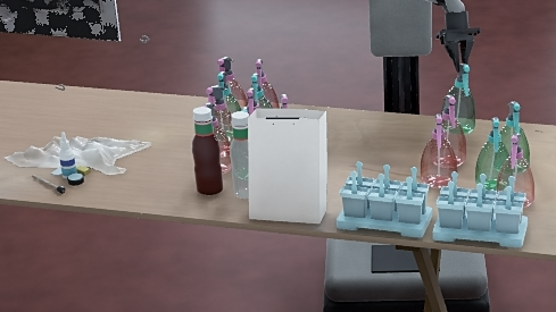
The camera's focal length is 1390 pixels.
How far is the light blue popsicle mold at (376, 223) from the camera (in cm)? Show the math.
Real size ≈ 21.1 cm
Edges: (336, 224), (429, 222)
Size in pixels = √((429 − 336)² + (224 − 222)²) = 93 px
Distance from the camera = focal length × real size ÷ size in pixels = 1390 × 21.1 ÷ 93 = 315.4 cm
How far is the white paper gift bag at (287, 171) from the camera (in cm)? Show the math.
Real size ≈ 25.7 cm
Edges: (287, 108), (287, 221)
Size in pixels = 221 − 108 = 113 px
Distance from the camera = focal length × real size ÷ size in pixels = 1390 × 25.7 ÷ 113 = 316.1 cm
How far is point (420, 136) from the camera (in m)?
3.551
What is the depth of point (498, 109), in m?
5.405
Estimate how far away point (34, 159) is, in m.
3.482
